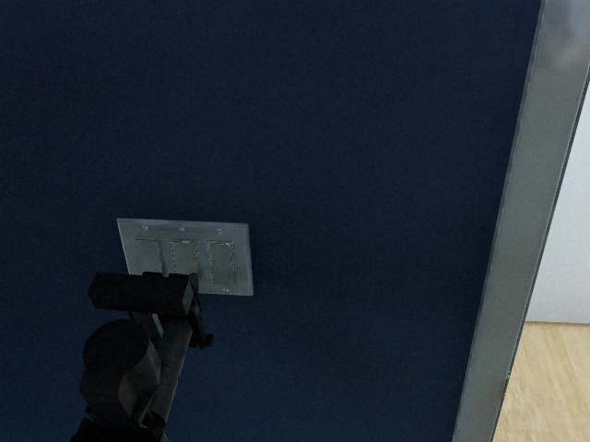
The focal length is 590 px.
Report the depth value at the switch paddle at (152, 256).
Approx. 74.2 centimetres
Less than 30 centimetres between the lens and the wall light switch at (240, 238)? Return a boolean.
False
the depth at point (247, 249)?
Approx. 72.5 centimetres
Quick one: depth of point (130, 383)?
Approx. 50.3 centimetres
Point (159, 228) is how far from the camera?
Approx. 71.8 centimetres
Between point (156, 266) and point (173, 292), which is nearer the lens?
Point (173, 292)
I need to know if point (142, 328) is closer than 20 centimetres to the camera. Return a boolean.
False
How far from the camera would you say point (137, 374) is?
Approx. 50.4 centimetres
